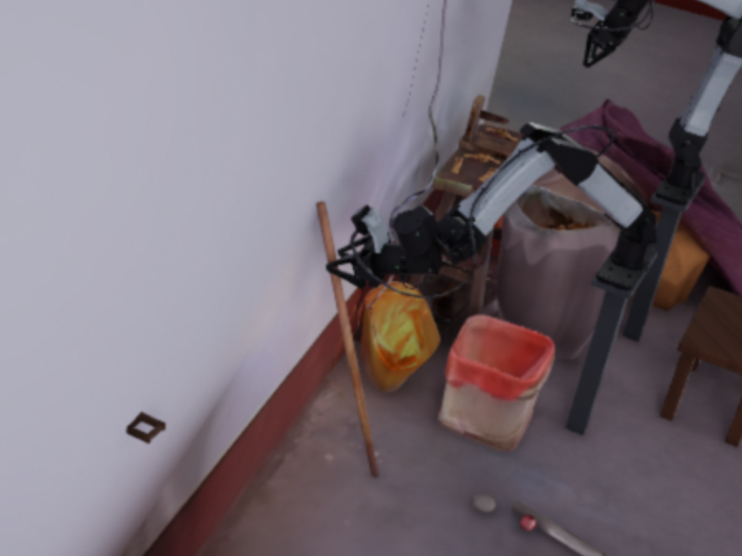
From this photo, how wide is the square bin near (489,374) in meters?
Answer:
0.20
